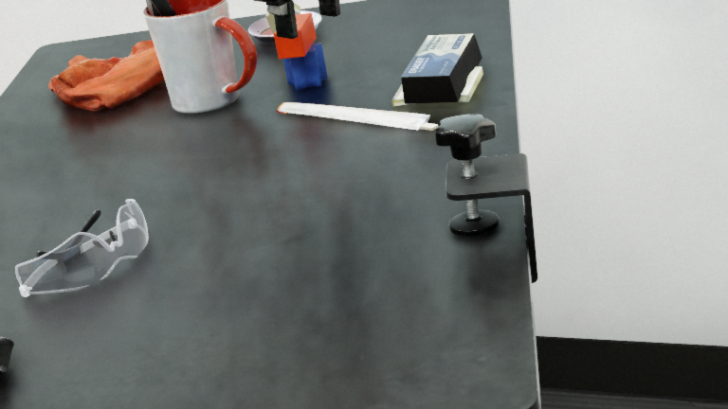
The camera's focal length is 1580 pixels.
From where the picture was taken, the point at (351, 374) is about 1.11 meters away.
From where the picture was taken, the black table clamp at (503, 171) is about 1.29 meters away.
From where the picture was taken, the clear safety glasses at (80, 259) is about 1.31 meters away.
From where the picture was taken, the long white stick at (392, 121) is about 1.55 meters away.
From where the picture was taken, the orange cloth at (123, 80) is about 1.75 meters away.
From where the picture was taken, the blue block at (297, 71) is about 1.68 meters away.
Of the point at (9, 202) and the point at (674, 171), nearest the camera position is the point at (9, 202).
